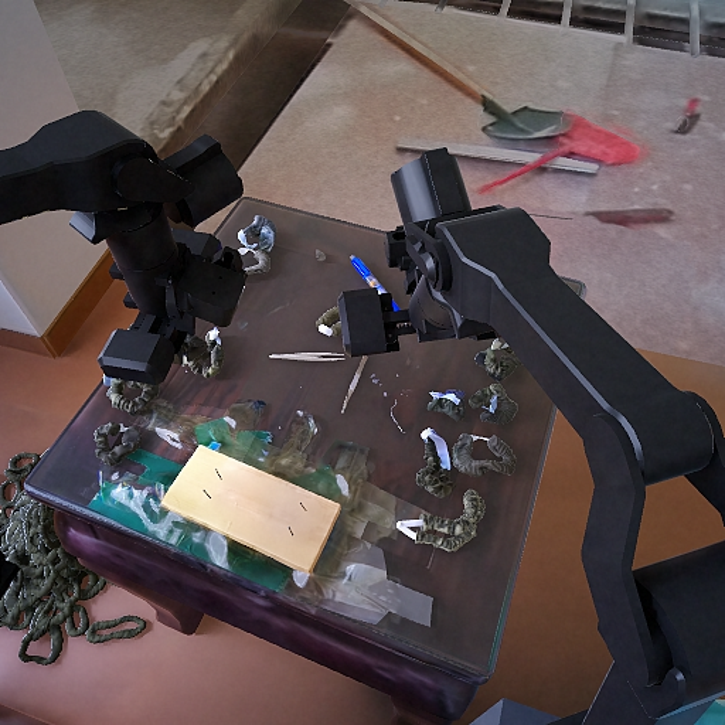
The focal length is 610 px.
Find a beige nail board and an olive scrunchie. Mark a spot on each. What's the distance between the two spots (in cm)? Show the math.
Beige nail board: at (218, 492), depth ≈ 68.7 cm
Olive scrunchie: at (472, 514), depth ≈ 67.4 cm
Gap in the image plane ≈ 28.4 cm
Depth gap = 68.7 − 67.4 = 1.3 cm
Distance = √(gap in the image plane² + depth gap²) = √(28.4² + 1.3²) = 28.4 cm
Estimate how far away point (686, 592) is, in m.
0.26
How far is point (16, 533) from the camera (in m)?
1.24
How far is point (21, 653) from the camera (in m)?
1.15
